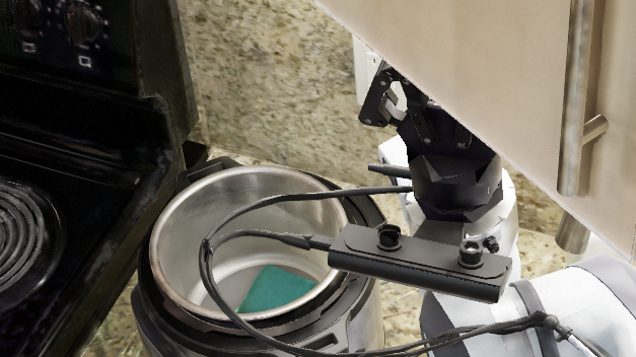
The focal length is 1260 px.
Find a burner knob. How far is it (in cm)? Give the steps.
Pixel: (75, 21)
Edges: (76, 3), (86, 39)
Size in pixels = √((86 − 76)² + (39 − 3)²) = 37 px
True size ≈ 4.3 cm
Depth = focal length × true size / size in pixels = 1260 × 4.3 / 37 = 146.4 cm
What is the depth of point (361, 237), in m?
0.952
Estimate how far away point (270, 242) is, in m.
1.396
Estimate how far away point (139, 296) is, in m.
1.255
